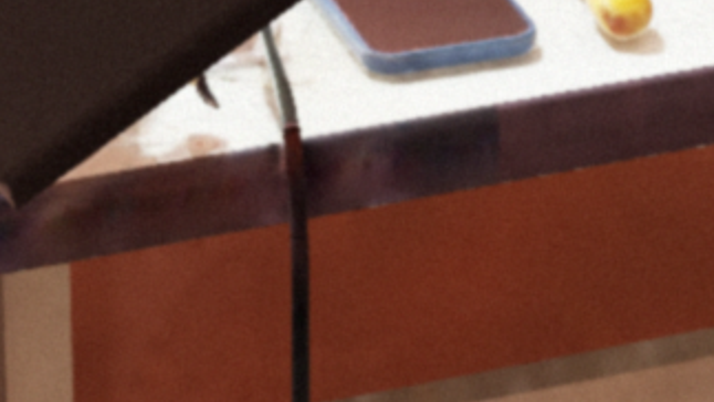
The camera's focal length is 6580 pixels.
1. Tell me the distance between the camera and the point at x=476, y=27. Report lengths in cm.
Approximately 293 centimetres
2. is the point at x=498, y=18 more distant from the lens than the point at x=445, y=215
No
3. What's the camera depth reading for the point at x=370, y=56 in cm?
Approximately 291 centimetres
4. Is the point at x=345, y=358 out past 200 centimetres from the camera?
Yes
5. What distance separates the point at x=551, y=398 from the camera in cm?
Approximately 336 centimetres
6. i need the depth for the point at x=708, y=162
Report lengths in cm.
Approximately 362 centimetres
